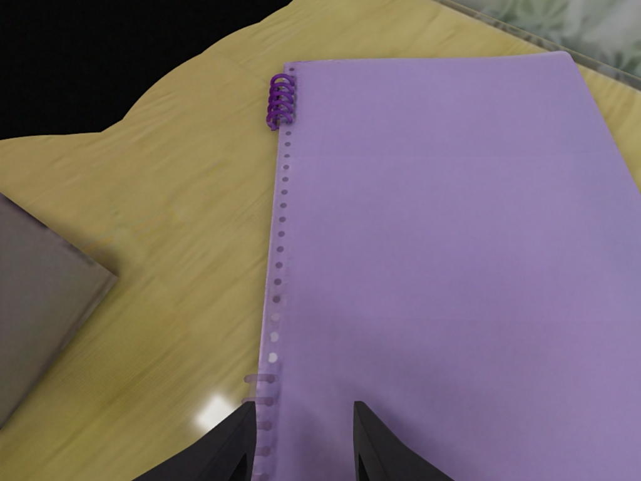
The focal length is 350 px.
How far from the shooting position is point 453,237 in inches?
7.66

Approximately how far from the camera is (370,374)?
0.163 metres

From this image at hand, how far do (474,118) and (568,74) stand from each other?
0.084 meters

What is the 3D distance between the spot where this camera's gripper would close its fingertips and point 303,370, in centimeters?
5.3

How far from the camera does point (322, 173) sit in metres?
0.219

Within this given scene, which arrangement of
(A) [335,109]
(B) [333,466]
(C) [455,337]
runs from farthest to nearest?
(A) [335,109] → (C) [455,337] → (B) [333,466]

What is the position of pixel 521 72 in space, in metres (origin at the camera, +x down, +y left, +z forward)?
(-0.122, -0.145, 0.256)

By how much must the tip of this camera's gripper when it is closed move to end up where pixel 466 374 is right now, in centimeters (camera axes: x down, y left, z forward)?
(0.4, -7.1, 4.9)

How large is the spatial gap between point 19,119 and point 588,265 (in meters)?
0.228

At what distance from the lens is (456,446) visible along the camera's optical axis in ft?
0.485

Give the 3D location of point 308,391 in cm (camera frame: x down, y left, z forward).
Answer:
(6.8, 0.6, 16.0)

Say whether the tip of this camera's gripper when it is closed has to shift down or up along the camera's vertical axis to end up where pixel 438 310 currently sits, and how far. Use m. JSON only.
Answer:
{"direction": "up", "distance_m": 0.022}

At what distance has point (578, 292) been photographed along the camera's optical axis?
0.177 meters

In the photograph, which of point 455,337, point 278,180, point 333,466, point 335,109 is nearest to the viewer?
point 333,466

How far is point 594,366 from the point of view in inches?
6.33

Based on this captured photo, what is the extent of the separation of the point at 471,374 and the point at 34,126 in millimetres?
180

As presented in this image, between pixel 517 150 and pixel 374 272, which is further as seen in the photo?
pixel 517 150

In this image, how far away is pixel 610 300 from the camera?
175 millimetres

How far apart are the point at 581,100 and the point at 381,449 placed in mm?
271

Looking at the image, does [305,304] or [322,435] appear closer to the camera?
[322,435]

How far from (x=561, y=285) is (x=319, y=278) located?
4.83 inches

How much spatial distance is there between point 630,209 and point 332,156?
0.567 ft

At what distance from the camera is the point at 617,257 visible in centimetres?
18.6

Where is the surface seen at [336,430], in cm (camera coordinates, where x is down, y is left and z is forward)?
(8.2, -0.7, 15.2)

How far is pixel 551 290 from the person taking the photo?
0.178 m

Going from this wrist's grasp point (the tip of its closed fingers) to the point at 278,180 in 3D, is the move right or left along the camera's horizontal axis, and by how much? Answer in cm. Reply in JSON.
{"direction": "left", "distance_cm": 2.1}

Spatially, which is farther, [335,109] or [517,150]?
[335,109]
